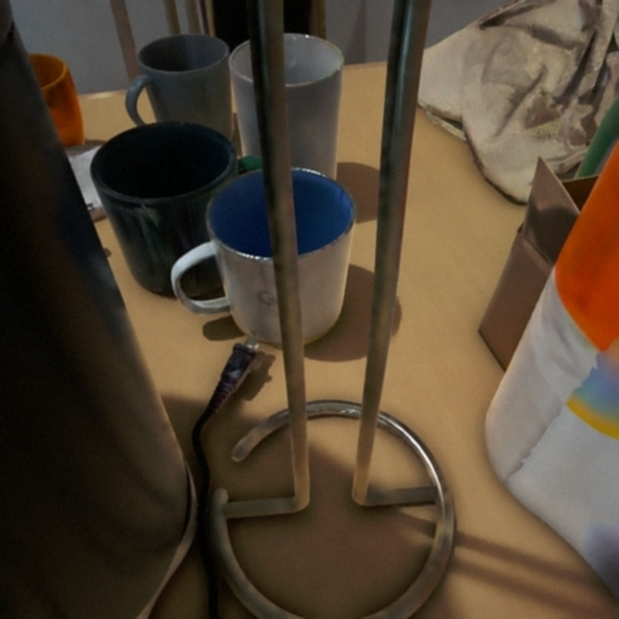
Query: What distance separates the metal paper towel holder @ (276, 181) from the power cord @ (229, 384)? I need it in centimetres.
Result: 22.0
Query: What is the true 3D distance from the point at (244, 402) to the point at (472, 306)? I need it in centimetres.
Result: 18.7
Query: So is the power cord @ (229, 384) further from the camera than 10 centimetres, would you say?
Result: yep
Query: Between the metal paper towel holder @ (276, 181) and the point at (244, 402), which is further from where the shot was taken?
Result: point at (244, 402)
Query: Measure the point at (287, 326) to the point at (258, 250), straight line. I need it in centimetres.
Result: 24.6
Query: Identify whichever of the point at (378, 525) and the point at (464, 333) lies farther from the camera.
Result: point at (464, 333)
